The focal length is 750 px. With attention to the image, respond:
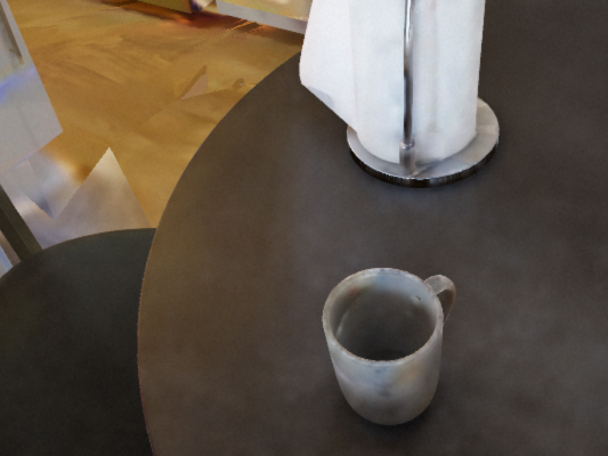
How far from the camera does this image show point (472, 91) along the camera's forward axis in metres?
0.764

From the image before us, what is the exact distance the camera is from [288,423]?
61.7cm

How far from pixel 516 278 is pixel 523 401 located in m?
0.129

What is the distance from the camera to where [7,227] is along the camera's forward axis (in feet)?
3.930

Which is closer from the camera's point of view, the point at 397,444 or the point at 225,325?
the point at 397,444

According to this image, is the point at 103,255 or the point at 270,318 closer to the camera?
the point at 270,318

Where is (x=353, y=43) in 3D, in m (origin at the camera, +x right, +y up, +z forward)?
(0.049, 0.183, 0.744)

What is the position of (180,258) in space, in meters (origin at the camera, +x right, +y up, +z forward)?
(-0.125, -0.031, 0.762)

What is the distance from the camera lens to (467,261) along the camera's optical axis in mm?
714

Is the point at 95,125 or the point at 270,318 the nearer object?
the point at 270,318

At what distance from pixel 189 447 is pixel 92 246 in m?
0.634

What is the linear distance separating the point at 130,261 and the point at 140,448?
0.313 meters

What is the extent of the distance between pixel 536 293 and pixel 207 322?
304 millimetres

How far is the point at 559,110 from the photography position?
85.1cm

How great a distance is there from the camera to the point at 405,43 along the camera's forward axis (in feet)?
2.218

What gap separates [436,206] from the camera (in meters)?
0.769

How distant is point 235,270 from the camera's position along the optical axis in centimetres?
74.1
